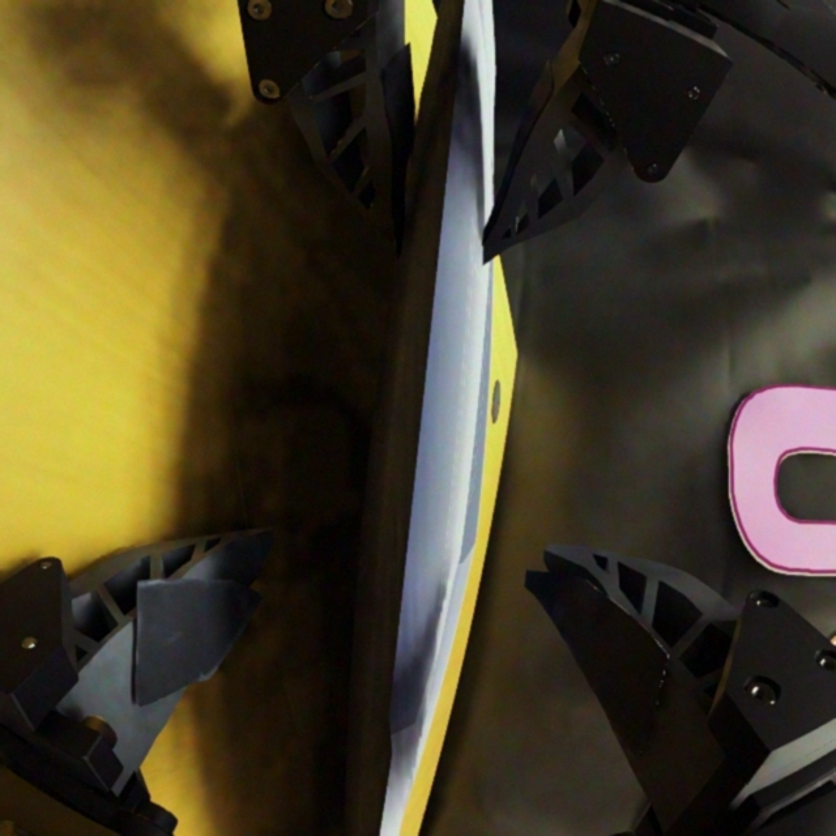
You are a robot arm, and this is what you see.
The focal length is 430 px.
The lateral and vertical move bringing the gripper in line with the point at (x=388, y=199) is 0.4 centimetres to the left and 10.1 centimetres up.
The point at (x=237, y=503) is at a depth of 12.3 centimetres.
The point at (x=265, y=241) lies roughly 10.7 centimetres from the fingertips.
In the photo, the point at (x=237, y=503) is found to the left of the gripper.
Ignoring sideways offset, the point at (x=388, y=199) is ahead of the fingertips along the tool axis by 1.3 centimetres.
